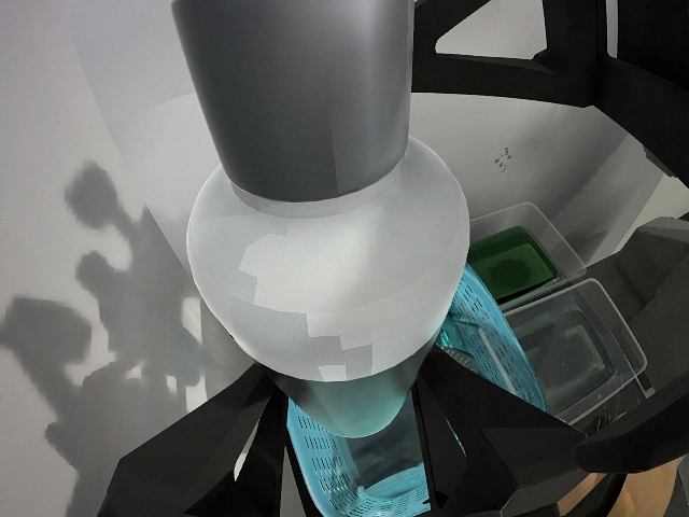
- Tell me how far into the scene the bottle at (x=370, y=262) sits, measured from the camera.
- about 0.038 meters
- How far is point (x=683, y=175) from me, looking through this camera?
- about 0.052 meters
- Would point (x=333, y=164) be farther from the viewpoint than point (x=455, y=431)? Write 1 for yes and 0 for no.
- 0
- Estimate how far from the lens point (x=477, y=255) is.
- about 0.386 meters
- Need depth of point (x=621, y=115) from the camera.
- about 0.070 meters
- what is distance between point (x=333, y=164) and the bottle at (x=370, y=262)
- about 0.012 meters
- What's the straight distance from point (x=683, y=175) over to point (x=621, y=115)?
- about 0.029 meters
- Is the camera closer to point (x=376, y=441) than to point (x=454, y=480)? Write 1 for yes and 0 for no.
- 0
